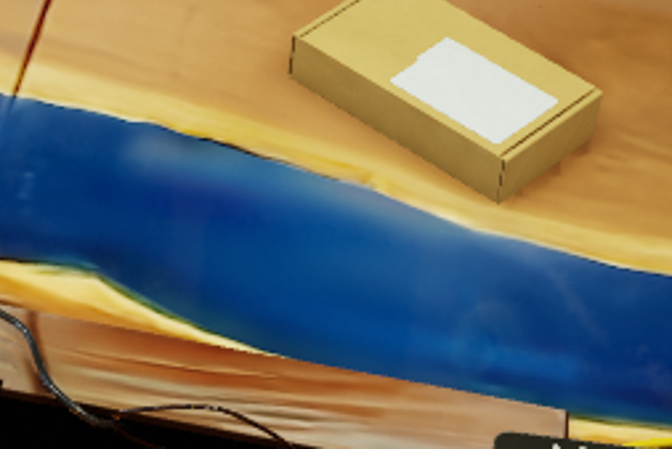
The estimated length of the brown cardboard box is 0.22 m.
